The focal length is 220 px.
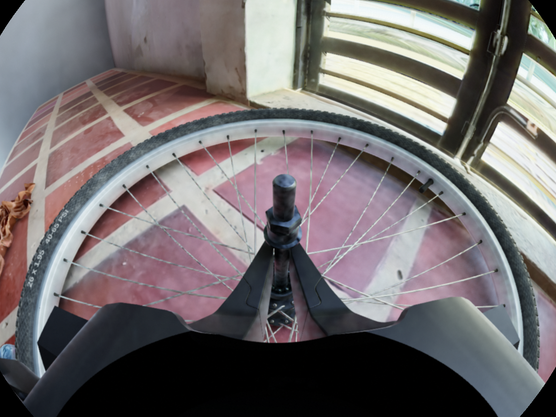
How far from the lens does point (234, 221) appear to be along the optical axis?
0.278 meters

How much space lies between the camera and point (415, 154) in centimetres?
29.1

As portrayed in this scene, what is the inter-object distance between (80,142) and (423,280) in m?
0.813

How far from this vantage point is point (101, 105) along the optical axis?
25.46 inches

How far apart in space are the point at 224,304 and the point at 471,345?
82 mm

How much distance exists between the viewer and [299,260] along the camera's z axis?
4.13 inches

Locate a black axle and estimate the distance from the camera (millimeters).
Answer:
(285, 216), 92 millimeters

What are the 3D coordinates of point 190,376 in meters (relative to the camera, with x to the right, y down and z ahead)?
(-0.006, 0.013, 0.012)

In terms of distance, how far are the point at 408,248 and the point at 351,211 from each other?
94mm

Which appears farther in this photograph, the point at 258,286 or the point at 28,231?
the point at 28,231

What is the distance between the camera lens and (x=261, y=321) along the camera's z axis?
0.290 ft

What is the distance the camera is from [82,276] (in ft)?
0.668

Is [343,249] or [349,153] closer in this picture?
[343,249]

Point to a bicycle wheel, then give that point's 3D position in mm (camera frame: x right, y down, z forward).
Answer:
(93,198), at (-253, -12, 233)

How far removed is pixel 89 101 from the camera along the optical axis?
72.8 centimetres

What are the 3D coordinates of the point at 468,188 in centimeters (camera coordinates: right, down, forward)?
(27.1, -2.6, 23.5)

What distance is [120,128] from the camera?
466mm

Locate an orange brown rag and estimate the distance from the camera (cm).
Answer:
(25, 208), 26.1 cm
